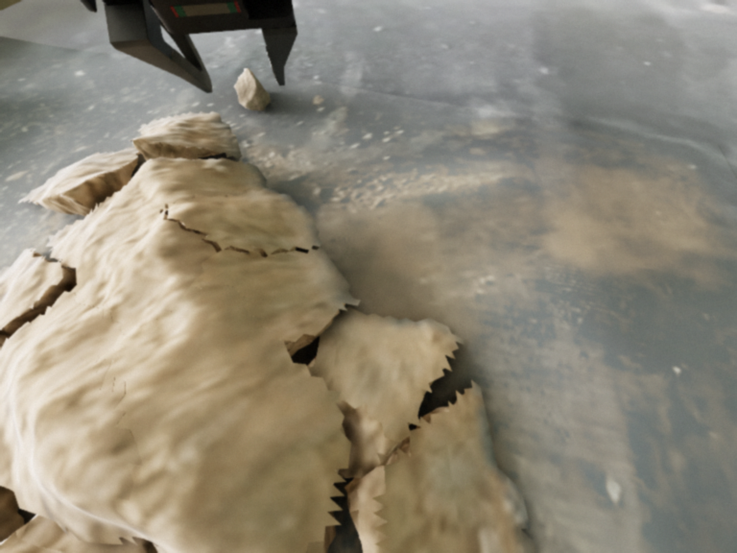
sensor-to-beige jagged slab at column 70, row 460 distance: 67 millimeters
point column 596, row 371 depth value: 133 millimeters
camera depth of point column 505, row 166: 203 millimeters
